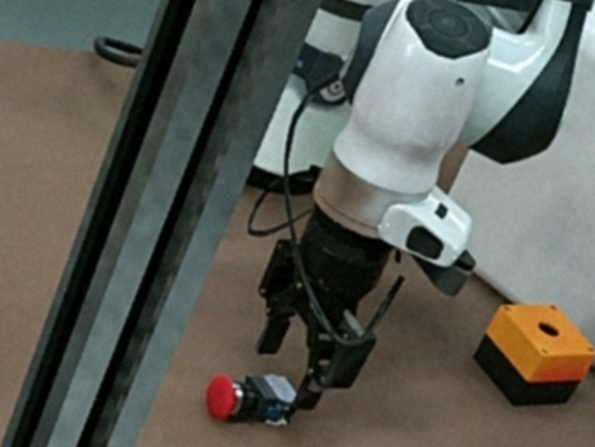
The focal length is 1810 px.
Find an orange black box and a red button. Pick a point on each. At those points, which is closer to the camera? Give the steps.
Orange black box: pixel (531, 338), depth ≈ 172.4 cm
Red button: pixel (229, 399), depth ≈ 156.5 cm
Compare the depths: 156.5 < 172.4
Closer: red button
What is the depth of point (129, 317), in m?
0.707
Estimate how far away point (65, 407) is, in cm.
72.2
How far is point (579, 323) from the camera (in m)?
1.829
